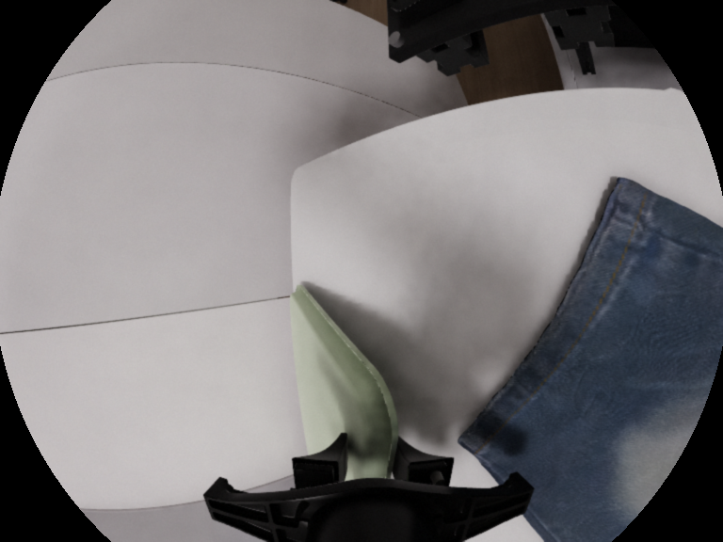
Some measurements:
For this image, determine the depth of the spot at pixel (x=499, y=257).
[A] 125 millimetres
[B] 216 millimetres
[A]
Where along the depth axis is the spot at pixel (x=428, y=204), counting from the camera?
[A] 83 millimetres
[B] 160 millimetres
[B]
Estimate how far from the lens the spot at pixel (x=535, y=381) is.
[A] 104 millimetres
[B] 54 millimetres
[C] 201 millimetres
[D] 28 millimetres
[A]
Where along the depth axis is the spot at pixel (x=106, y=164), counting from the camera?
[A] 208 millimetres
[B] 338 millimetres
[A]
Determine the distance from the spot at pixel (x=499, y=257) to the spot at pixel (x=254, y=168).
[A] 367 millimetres
[B] 1568 millimetres
[C] 758 millimetres
[A]
